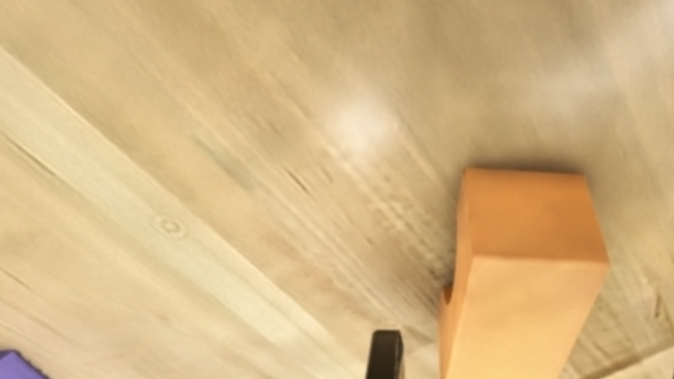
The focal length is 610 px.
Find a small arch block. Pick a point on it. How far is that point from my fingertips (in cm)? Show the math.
Where the fingertips would meet: at (531, 353), depth ≈ 16.5 cm
Small arch block: at (513, 318), depth ≈ 17.9 cm
Ahead = object depth - fingertip depth = 17.9 - 16.5 = 1.4 cm
Right of the fingertips ≈ -0.2 cm
Down from the fingertips ≈ -0.8 cm
Total distance = sqrt(ahead^2 + right^2 + down^2) = sqrt(1.4^2 + (-0.2)^2 + (-0.8)^2) = 1.6 cm
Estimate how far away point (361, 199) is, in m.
0.200
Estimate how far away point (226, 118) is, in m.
0.179
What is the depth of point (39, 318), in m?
0.257
